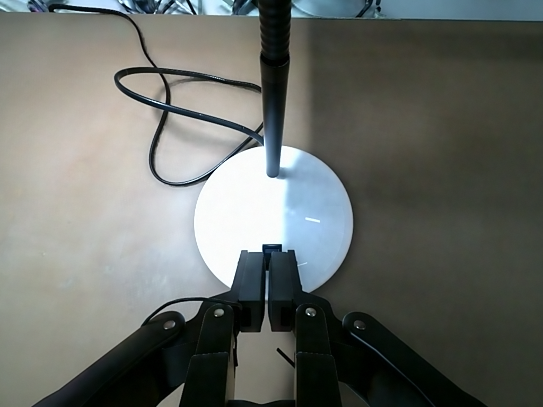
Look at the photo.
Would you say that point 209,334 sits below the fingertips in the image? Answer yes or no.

Yes

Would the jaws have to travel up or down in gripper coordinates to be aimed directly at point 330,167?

Up

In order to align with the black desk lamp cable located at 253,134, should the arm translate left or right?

Left

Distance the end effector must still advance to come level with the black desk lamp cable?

6.6cm

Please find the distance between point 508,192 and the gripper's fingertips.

24.1cm

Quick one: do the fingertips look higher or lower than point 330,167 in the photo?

Lower

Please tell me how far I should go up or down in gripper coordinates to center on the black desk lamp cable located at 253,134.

Up 8.5cm

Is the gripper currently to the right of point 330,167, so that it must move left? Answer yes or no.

No

